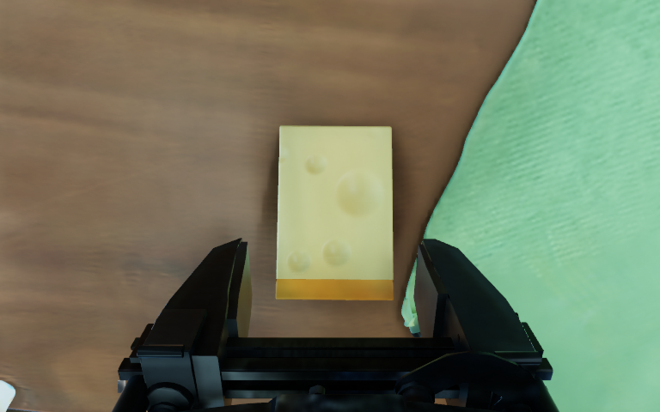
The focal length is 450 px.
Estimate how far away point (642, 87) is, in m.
0.140
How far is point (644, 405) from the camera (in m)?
0.203
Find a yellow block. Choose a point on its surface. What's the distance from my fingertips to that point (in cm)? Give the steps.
Where the fingertips would meet: pixel (333, 266), depth: about 14.6 cm
Yellow block: pixel (354, 262), depth: about 14.0 cm
Forward = object depth - fingertip depth = 14.0 - 14.6 = -0.6 cm
Right of the fingertips: about 0.6 cm
Down from the fingertips: about -0.2 cm
Distance = sqrt(forward^2 + right^2 + down^2) = sqrt((-0.6)^2 + 0.6^2 + (-0.2)^2) = 0.9 cm
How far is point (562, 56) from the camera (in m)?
0.136
